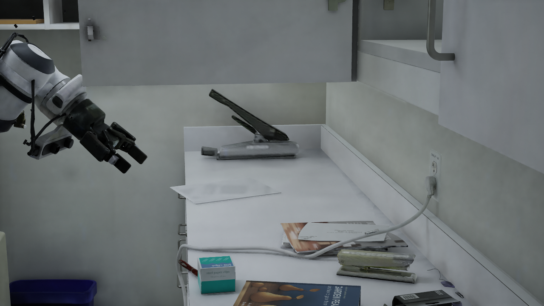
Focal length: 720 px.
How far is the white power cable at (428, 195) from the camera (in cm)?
177.6
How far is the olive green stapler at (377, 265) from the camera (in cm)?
159.2
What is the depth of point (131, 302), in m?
3.161
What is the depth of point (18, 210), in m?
3.020
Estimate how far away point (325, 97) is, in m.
3.085
